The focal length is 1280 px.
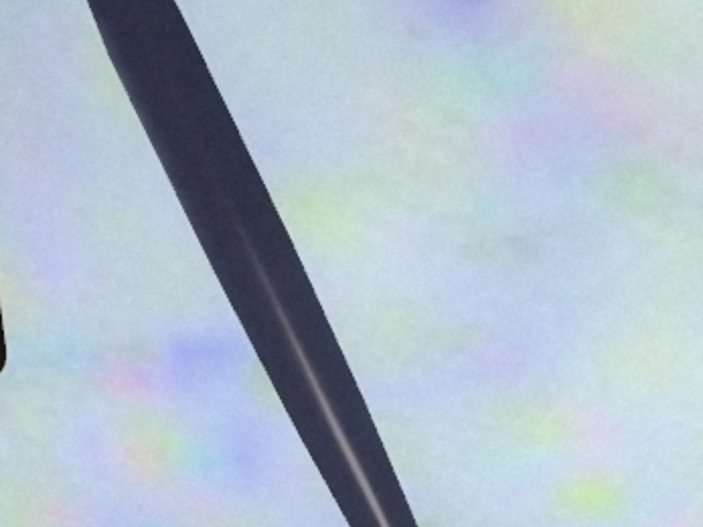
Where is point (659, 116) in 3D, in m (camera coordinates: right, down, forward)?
(0.023, -0.011, 0.093)

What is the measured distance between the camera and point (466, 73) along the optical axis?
9.2cm

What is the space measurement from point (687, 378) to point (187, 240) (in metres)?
0.045

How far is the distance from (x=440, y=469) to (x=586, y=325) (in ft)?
0.076

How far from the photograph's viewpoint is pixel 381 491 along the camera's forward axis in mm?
115

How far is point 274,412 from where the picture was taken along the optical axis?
0.118m

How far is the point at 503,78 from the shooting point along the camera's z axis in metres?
0.092

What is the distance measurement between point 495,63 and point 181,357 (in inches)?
1.60

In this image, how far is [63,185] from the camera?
10.2cm

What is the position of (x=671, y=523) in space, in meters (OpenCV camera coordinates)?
(0.032, 0.026, 0.125)

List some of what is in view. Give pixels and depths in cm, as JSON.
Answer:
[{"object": "long thin strip", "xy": [201, 175], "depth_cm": 9.2}]

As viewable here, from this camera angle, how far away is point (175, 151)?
0.090m

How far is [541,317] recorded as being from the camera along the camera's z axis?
0.108 meters

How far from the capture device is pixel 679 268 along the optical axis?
103 millimetres
